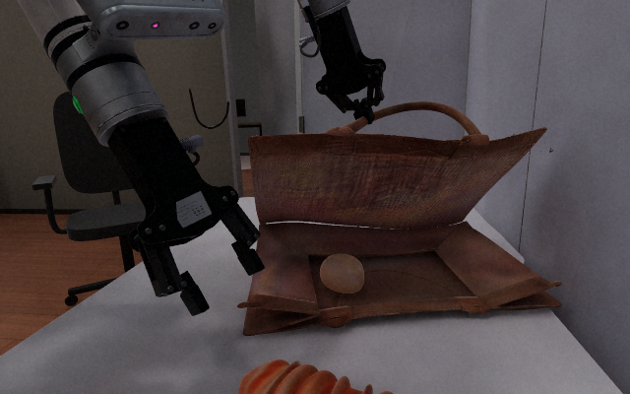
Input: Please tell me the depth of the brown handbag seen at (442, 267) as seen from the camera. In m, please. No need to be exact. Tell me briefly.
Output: 0.54 metres, roughly.
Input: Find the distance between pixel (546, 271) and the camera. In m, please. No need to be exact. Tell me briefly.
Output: 0.50 metres, roughly.
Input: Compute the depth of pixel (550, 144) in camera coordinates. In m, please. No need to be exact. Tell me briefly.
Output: Around 0.49 metres.
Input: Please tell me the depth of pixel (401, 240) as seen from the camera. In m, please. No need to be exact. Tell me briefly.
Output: Depth: 0.62 metres.
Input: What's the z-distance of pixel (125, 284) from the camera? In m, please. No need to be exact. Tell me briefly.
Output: It's about 0.53 metres away.
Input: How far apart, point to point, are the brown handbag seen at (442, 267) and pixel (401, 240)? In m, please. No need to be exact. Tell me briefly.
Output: 0.09 metres or so.
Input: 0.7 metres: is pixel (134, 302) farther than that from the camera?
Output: no
